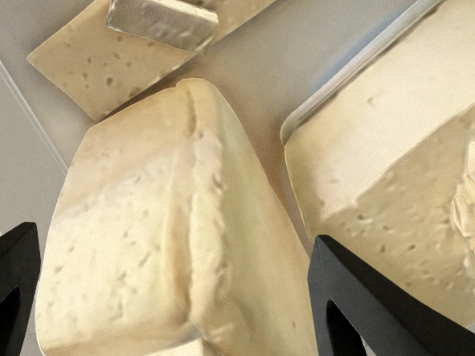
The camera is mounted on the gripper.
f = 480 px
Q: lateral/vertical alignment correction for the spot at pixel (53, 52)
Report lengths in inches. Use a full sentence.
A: To face the spot at pixel (53, 52) head-on, the hand should translate 2.5 inches to the left and 0.1 inches up.
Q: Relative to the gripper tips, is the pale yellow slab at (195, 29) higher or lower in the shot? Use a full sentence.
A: The pale yellow slab at (195, 29) is higher in the shot.
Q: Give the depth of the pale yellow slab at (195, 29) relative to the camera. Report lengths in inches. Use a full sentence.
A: Measured from the camera, the pale yellow slab at (195, 29) is 8.6 inches away.
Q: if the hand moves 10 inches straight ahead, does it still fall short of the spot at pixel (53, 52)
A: No.
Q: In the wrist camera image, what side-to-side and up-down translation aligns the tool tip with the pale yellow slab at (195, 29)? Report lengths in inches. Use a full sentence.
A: You point straight at the pale yellow slab at (195, 29) after moving 0.2 inches to the right and 0.7 inches up.
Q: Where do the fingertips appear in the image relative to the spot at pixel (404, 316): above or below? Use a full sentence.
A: In the image, the fingertips are above the spot at pixel (404, 316).
